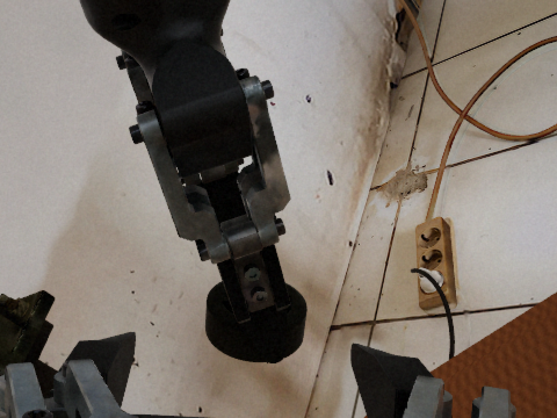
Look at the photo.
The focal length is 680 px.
**Question:** Side offset from my fingertips to the spot at (259, 321)? Tell me briefly.
**Answer:** That's 0.3 inches to the right.

**Question:** Quick check: fingertips to the spot at (259, 321), along the approach axis, how far? Tell me briefly.
**Answer:** Close to 0.6 inches.

